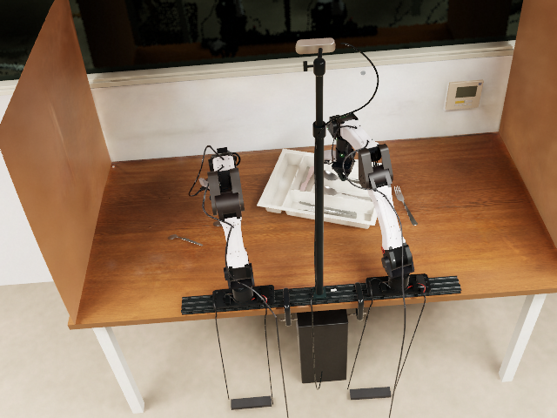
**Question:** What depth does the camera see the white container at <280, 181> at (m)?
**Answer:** Around 2.43 metres.

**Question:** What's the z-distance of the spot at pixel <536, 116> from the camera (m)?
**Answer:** Around 2.16 metres.

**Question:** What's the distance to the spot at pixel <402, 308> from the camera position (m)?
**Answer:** Around 2.86 metres.

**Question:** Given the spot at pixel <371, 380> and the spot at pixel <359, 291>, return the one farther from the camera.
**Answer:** The spot at pixel <371, 380>.

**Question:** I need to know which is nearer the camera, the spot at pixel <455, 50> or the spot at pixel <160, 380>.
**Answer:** The spot at pixel <455, 50>.

